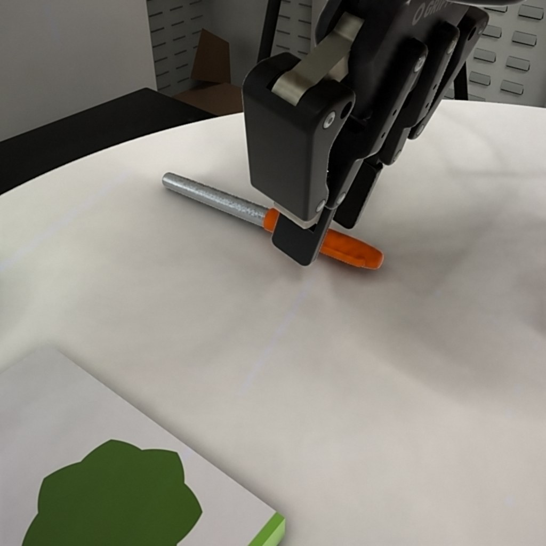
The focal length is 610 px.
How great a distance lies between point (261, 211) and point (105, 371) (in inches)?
4.61

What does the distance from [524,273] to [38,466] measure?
0.227 m

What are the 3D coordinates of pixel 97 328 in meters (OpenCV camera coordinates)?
(-0.075, 0.024, 0.262)

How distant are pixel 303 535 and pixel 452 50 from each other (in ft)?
0.575

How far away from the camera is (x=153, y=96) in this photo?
40.50 inches

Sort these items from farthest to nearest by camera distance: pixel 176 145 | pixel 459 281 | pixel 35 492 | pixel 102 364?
pixel 176 145 → pixel 459 281 → pixel 102 364 → pixel 35 492

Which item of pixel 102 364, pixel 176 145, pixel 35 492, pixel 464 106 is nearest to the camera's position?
pixel 35 492

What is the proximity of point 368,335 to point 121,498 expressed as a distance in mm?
120

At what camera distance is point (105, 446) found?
203 mm

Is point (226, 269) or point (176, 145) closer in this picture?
point (226, 269)

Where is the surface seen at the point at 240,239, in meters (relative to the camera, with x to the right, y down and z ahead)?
(-0.017, -0.017, 0.312)

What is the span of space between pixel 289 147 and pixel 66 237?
0.562ft

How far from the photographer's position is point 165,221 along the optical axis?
325 mm

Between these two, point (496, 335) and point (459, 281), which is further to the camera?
point (459, 281)

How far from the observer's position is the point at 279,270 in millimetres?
293

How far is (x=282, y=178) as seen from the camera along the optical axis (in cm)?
20.4

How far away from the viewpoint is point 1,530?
0.590ft

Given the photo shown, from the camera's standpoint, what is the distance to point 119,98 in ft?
3.347

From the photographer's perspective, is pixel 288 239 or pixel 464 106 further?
pixel 464 106

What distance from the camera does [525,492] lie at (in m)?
0.201

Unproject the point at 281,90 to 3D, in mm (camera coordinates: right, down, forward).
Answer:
(2, -52, 175)

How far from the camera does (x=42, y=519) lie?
0.599 ft

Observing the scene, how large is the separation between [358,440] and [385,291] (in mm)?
84
